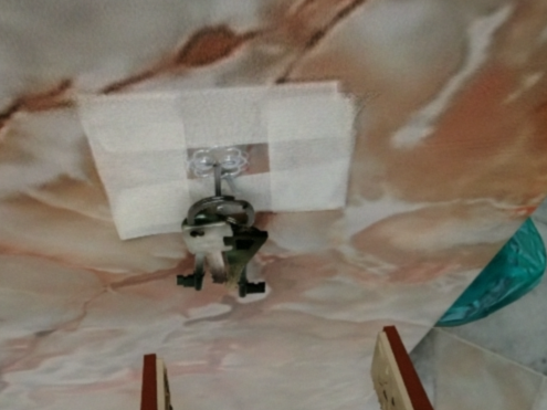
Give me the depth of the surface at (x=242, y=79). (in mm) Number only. 219
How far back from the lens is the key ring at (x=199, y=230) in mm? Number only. 291
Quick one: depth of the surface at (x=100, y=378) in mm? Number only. 510
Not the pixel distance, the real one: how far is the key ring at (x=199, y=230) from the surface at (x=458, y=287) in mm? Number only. 220
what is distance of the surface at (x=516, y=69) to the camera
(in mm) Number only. 234
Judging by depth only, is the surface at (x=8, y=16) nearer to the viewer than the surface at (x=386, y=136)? yes
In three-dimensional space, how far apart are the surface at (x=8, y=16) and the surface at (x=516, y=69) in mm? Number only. 171
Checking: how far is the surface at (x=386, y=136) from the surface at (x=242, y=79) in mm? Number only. 72
